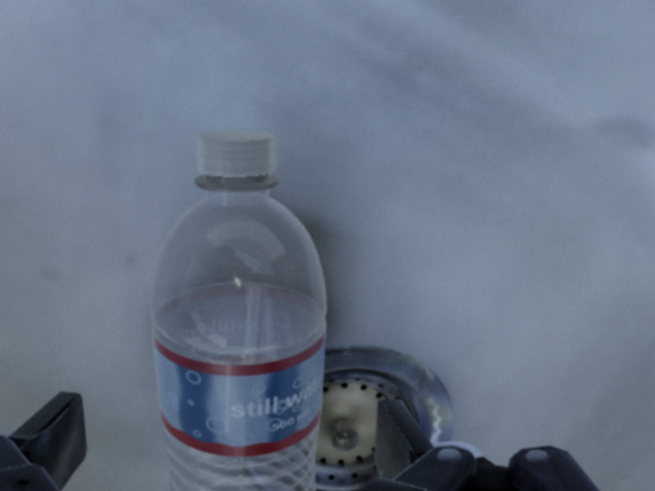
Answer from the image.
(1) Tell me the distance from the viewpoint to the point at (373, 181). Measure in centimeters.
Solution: approx. 22.9 cm
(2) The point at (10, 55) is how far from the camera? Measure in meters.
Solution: approx. 0.194 m
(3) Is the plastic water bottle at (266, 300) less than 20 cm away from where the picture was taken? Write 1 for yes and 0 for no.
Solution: 1
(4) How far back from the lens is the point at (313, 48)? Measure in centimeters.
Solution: approx. 20.3 cm
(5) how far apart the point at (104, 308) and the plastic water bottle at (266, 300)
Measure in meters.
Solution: approx. 0.102 m
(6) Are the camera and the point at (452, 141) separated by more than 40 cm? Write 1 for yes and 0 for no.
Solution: 0
